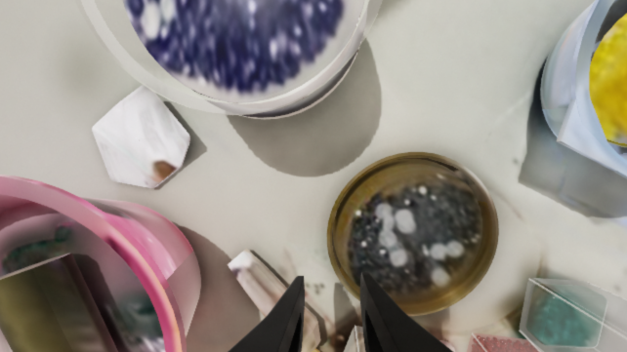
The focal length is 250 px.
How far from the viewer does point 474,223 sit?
15.7cm

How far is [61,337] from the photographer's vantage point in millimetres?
113

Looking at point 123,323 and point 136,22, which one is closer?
point 136,22

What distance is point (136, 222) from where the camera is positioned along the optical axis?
138 mm

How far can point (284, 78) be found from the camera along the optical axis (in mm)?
100

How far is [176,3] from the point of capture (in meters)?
0.097

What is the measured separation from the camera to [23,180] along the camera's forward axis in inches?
4.30

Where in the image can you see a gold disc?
[397, 234]

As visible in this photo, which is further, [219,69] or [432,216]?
[432,216]

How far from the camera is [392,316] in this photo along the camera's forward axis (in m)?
0.068

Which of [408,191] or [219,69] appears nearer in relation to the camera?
[219,69]

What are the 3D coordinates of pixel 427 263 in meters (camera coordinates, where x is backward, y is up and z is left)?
(-0.160, -0.059, -0.077)

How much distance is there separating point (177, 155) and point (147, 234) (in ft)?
0.171

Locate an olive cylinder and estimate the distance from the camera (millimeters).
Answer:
[34,325], 109 millimeters

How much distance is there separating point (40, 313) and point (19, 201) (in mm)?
61

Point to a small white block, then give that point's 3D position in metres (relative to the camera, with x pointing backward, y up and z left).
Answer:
[129,150], at (-0.166, 0.015, 0.115)

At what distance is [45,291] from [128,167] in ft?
0.258

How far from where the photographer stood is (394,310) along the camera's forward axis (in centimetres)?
7.1

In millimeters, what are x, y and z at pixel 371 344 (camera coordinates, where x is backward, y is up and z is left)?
(-86, -61, -22)
